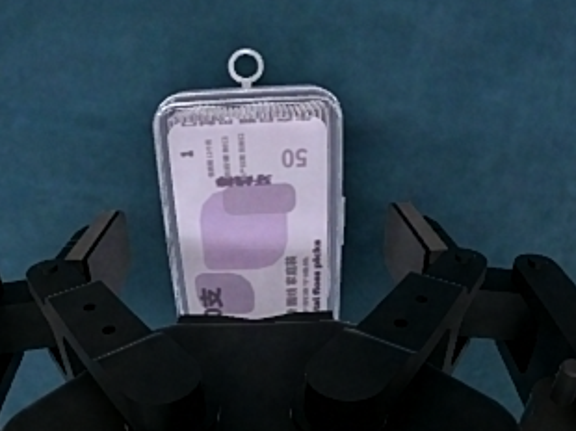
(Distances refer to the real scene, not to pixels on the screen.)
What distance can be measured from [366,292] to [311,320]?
0.352 ft

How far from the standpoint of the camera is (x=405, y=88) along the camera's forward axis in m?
0.161

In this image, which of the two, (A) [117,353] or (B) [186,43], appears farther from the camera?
(B) [186,43]

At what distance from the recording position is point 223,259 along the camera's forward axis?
0.154 metres

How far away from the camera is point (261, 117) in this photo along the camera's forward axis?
0.141 metres

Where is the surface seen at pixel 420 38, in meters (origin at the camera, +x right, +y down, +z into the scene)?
(0.048, -0.063, 0.154)

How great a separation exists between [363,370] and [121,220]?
103 millimetres

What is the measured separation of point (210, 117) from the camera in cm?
14.1

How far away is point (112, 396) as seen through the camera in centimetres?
6.4

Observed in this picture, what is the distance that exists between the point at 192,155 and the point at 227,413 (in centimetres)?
9.1

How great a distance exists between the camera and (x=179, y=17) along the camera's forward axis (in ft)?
0.481

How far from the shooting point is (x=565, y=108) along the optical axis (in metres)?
0.168

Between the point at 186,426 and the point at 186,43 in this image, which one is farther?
the point at 186,43

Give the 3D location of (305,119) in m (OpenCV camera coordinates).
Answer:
(0.005, -0.029, 0.138)

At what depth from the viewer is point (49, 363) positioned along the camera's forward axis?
0.201 meters
